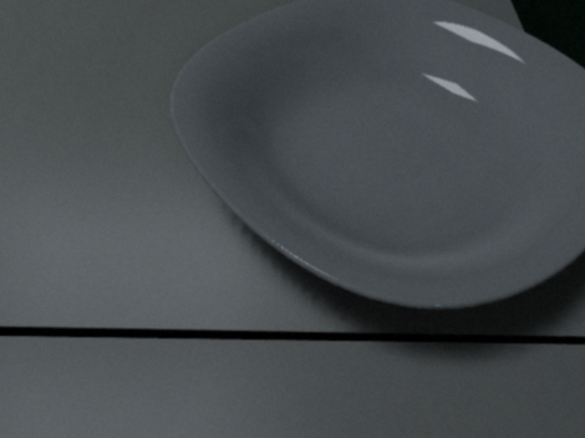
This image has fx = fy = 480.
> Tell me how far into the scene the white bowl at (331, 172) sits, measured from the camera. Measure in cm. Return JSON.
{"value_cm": 25.7}
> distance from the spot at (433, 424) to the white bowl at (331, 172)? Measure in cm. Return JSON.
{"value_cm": 13.2}
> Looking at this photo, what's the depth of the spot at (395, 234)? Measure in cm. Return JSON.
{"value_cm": 23.2}
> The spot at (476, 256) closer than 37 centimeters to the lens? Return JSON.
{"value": true}
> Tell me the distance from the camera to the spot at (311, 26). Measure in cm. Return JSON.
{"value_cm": 29.1}
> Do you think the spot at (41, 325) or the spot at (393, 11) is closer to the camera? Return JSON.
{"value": "spot at (41, 325)"}
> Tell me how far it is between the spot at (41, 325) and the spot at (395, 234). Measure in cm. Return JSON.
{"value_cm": 16.0}
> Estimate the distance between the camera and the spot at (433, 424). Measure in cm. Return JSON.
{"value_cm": 18.4}
